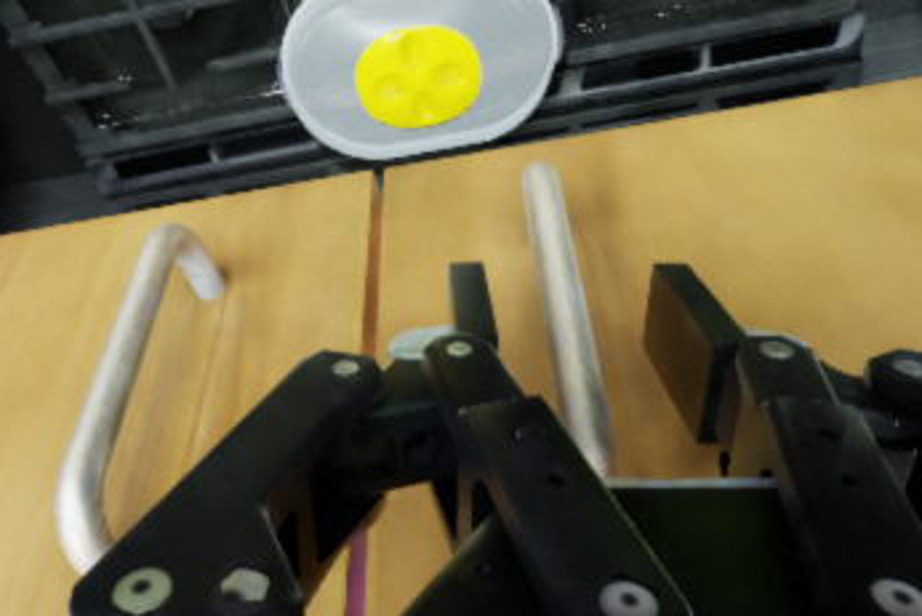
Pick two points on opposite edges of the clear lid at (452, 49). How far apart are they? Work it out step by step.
Actual size ≈ 24.9 cm
Edges: (280, 81), (562, 30)
Size in pixels = √((562 − 280)² + (81 − 30)²) = 287 px
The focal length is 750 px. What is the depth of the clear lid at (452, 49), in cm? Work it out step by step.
Distance = focal length × actual size ÷ size in pixels = 750 × 24.9 ÷ 287 = 65.1 cm
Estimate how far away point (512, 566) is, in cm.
8.3
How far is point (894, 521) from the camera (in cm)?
8.0
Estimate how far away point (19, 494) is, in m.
0.201
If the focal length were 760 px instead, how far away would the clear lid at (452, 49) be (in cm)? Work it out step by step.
Distance = focal length × actual size ÷ size in pixels = 760 × 24.9 ÷ 287 = 65.9 cm
